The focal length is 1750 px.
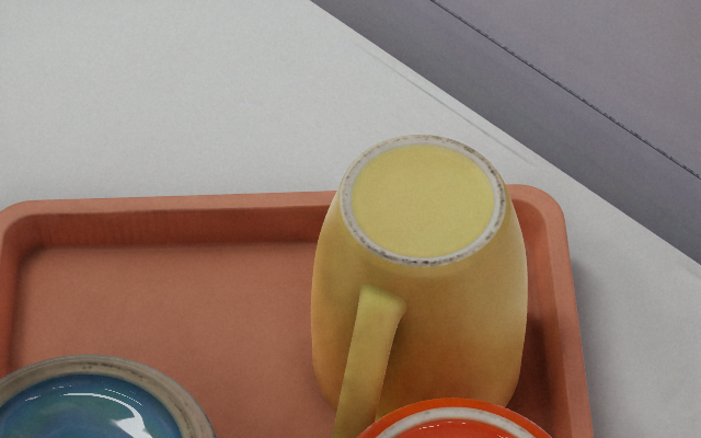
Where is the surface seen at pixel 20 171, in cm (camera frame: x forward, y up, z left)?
(75.3, 2.0, 14.2)

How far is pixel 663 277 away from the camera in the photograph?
72.1cm

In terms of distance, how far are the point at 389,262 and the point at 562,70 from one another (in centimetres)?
23.2

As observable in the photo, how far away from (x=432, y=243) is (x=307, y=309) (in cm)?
11.7

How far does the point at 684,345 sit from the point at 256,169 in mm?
195

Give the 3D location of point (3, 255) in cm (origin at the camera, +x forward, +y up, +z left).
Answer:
(68.4, -1.4, 13.5)

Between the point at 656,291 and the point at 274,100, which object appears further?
the point at 274,100

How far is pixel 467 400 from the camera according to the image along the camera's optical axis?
0.571 metres

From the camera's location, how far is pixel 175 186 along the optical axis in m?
0.749

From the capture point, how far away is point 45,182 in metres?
0.750

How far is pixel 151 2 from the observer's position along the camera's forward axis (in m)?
0.810

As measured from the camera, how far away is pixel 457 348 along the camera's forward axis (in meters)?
0.603

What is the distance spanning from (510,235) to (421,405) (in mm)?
68

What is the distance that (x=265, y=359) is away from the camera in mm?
676

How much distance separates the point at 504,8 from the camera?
30.74 inches

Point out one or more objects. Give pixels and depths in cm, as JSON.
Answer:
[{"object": "yellow mug", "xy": [439, 266], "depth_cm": 57.7}]

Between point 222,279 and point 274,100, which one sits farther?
point 274,100

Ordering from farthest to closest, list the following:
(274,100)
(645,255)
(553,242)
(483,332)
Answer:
(274,100) > (645,255) > (553,242) > (483,332)
